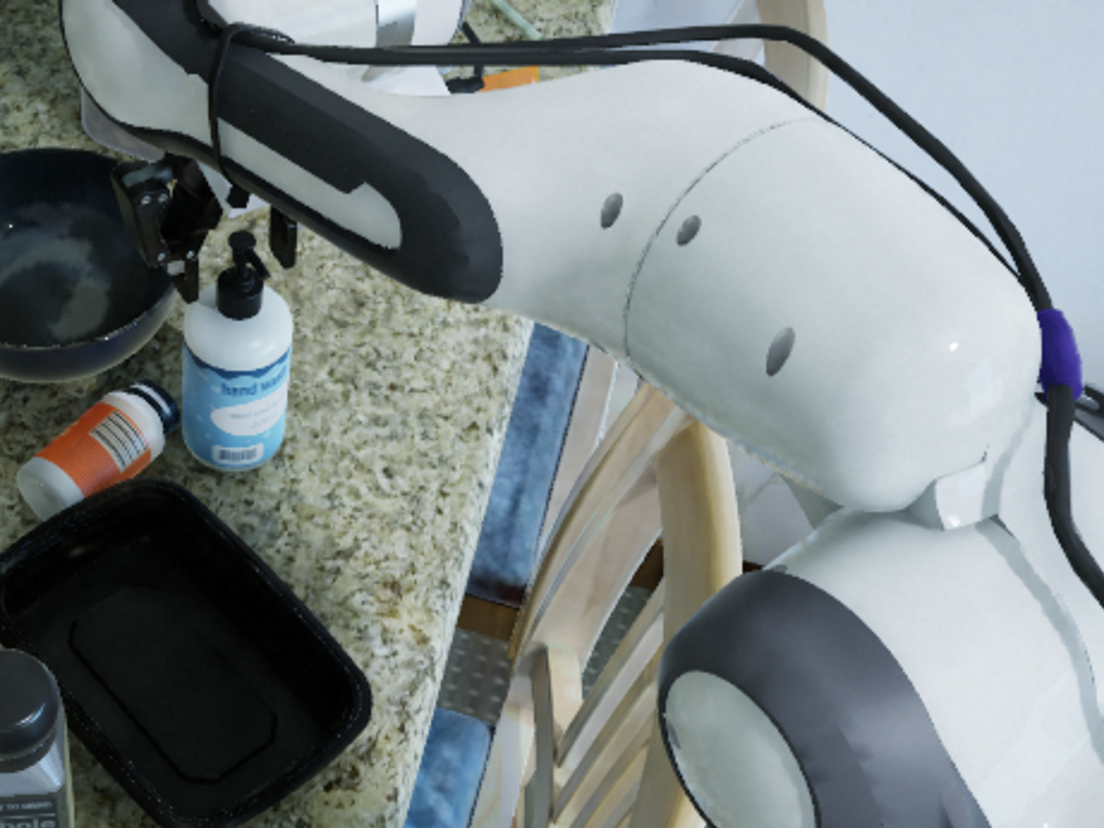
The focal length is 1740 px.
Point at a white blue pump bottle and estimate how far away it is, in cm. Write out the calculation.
Pixel: (226, 431)
Endpoints: (182, 375), (289, 380)
Apparent size = √((289 - 182)² + (380 - 375)²) = 107 px
Real size ≈ 6.6 cm
Distance from the camera = focal length × real size / apparent size = 1740 × 6.6 / 107 = 107.3 cm
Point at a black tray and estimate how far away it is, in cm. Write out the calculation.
Pixel: (125, 594)
Endpoints: (75, 736), (269, 567)
Apparent size = √((269 - 75)² + (736 - 567)²) = 257 px
Real size ≈ 15.3 cm
Distance from the camera = focal length × real size / apparent size = 1740 × 15.3 / 257 = 103.6 cm
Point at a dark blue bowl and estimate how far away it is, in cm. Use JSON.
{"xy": [8, 288], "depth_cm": 118.9}
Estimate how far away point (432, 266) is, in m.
0.623
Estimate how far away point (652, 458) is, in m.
1.146
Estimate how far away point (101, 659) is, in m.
1.024
